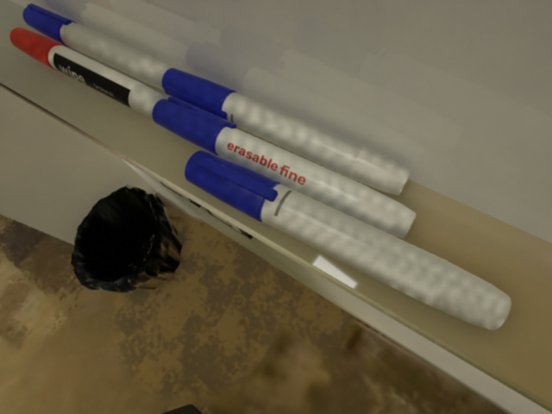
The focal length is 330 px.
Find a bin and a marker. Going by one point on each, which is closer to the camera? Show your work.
Bin: pixel (139, 242), depth ≈ 100.8 cm
Marker: pixel (326, 221), depth ≈ 13.2 cm
Depths: 13.2 < 100.8
Closer: marker
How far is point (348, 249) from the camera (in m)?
0.129
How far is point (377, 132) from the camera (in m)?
0.140
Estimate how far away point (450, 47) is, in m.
0.090
